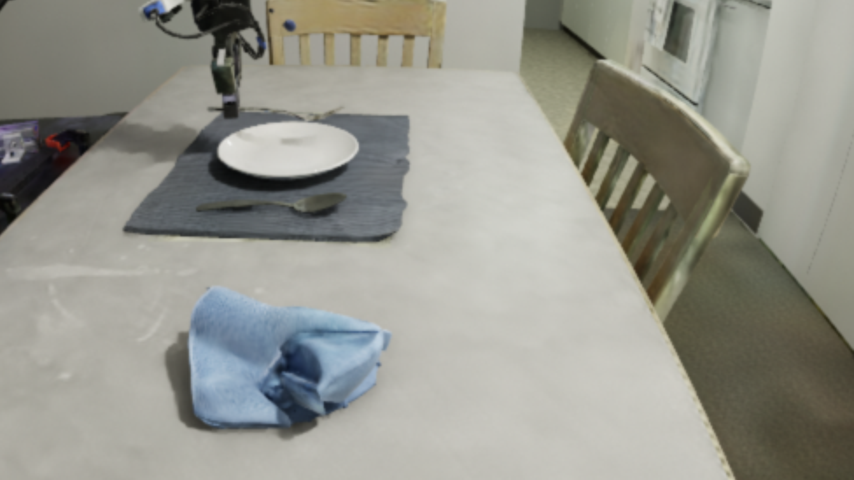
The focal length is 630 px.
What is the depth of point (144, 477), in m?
0.407
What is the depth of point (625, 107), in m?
0.892
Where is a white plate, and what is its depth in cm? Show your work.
Location: (284, 156)
Edge pixels: (217, 151), (357, 151)
Size in the image = 357 - 217 = 140 px
True size ~ 19.3 cm
Distance = focal length * true size / size in the image = 630 * 19.3 / 140 = 86.8 cm
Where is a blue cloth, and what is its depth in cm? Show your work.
Location: (237, 347)
Edge pixels: (189, 350), (367, 392)
Size in the image = sqrt((367 - 189)**2 + (392 - 350)**2) = 183 px
True size ~ 14.5 cm
Distance = focal length * true size / size in the image = 630 * 14.5 / 183 = 49.9 cm
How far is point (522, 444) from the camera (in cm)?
44.7
